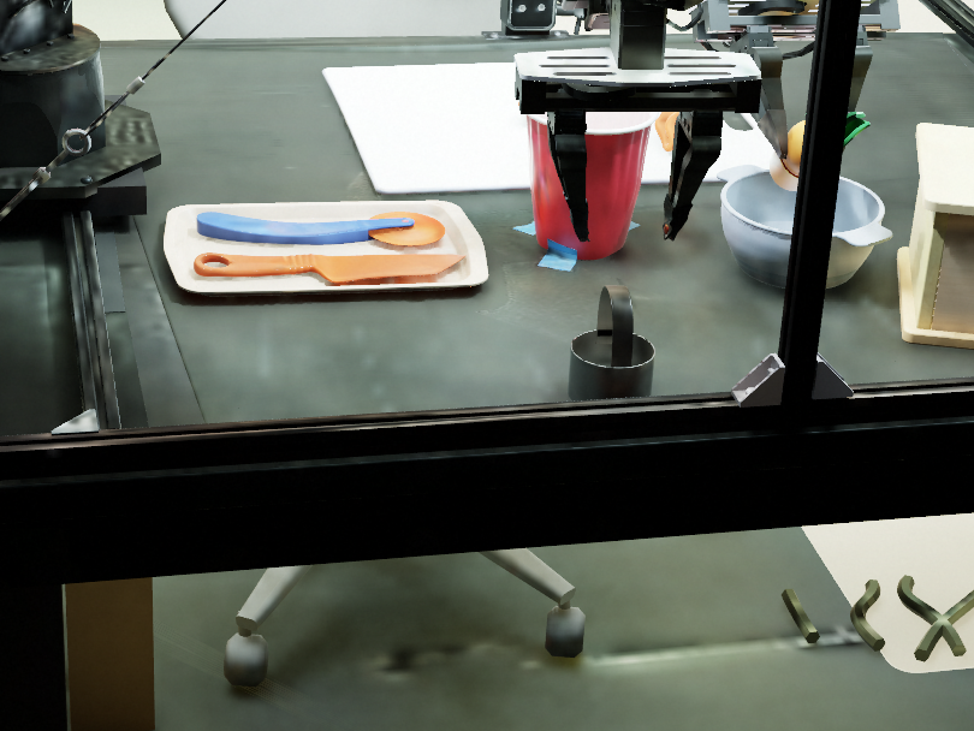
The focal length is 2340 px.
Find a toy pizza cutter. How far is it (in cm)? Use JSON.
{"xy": [231, 229], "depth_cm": 169.6}
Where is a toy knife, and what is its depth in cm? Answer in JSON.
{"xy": [376, 268], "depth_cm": 166.6}
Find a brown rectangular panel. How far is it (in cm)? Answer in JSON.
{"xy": [102, 654], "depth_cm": 236.9}
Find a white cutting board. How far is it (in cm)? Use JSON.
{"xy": [425, 142], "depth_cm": 189.3}
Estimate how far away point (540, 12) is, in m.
2.14
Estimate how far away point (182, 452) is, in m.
1.42
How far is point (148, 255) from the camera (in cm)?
167.8
